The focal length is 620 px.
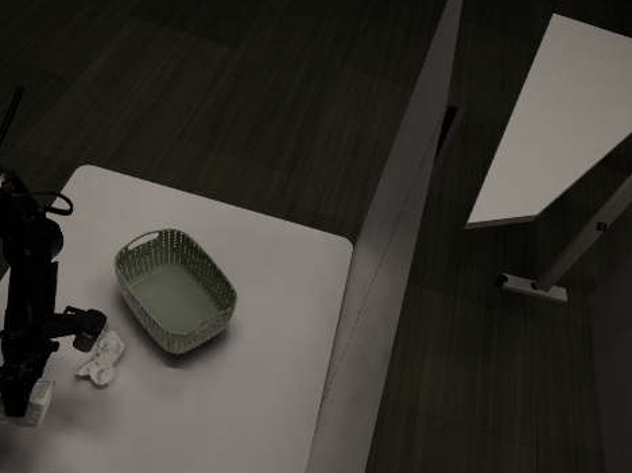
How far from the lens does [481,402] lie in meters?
2.003

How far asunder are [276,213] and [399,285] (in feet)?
6.172

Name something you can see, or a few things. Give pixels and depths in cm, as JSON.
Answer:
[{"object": "light green basket", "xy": [162, 310], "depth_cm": 113.3}, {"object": "crumpled white paper", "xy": [96, 371], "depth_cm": 102.3}]

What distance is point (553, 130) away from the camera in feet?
5.760

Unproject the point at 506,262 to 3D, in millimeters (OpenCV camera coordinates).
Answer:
(747, 101, 2431)

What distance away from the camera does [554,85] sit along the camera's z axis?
1.910m

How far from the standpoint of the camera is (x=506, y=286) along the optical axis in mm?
2310

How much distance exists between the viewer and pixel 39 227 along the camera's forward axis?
80.0 cm

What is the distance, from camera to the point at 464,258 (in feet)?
7.876

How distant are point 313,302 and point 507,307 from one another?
1291 millimetres

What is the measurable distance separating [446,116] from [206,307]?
68.5 centimetres

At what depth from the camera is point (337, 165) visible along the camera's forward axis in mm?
2597

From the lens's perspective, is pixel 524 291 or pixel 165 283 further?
pixel 524 291

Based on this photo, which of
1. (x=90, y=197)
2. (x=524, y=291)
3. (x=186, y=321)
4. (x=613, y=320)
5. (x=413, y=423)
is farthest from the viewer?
(x=524, y=291)

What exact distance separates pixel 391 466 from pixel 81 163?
152.2 centimetres

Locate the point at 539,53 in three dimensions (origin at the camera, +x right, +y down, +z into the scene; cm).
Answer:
(72.5, -59.3, 201.9)

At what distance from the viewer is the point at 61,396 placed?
1.001m

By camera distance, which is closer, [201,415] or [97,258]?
[201,415]
